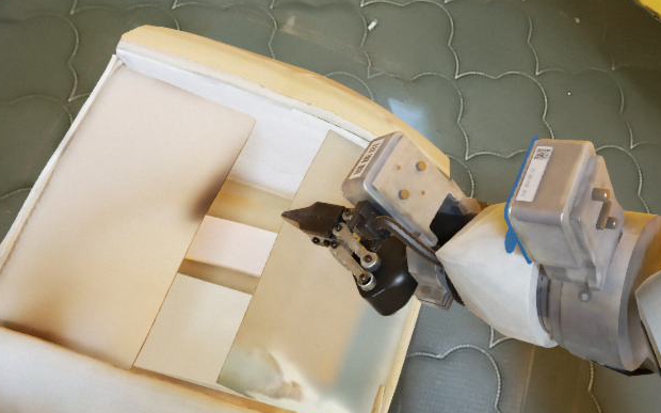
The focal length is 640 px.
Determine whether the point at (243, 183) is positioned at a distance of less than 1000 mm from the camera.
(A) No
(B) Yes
(B) Yes
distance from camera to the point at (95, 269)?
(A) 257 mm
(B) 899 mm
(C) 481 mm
(C) 481 mm
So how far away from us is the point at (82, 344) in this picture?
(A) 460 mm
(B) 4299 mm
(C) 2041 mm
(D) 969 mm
(A) 460 mm
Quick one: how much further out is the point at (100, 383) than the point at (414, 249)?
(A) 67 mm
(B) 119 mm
(B) 119 mm
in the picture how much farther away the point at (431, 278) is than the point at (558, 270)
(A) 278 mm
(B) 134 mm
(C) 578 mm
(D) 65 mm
(D) 65 mm
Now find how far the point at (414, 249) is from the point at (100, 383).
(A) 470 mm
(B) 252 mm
(B) 252 mm
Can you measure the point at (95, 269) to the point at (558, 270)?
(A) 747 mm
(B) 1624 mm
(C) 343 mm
(C) 343 mm
